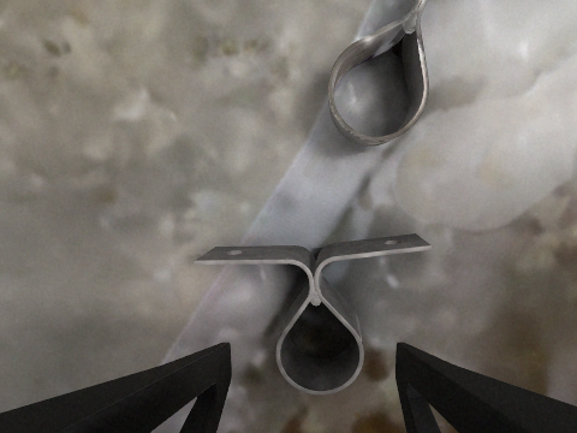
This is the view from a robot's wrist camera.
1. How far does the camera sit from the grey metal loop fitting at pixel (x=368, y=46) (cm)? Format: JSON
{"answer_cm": 11.3}
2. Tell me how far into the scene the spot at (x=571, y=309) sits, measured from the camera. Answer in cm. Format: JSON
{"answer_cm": 13.2}
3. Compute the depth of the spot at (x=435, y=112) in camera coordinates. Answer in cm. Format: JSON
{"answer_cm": 12.9}
